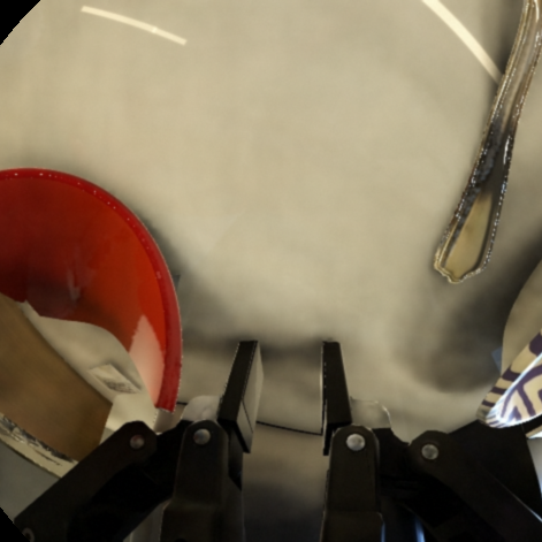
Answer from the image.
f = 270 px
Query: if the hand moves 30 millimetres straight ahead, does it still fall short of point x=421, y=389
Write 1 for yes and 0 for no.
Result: 0
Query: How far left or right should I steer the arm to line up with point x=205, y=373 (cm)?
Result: Roughly 4.2 centimetres to the left.
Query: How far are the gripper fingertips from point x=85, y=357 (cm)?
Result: 13.1 centimetres away.
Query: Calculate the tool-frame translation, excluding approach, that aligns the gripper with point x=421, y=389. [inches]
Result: You'd move 2.9 inches to the right and 1.7 inches down.
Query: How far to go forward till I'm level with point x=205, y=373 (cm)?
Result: Approximately 0.7 centimetres.
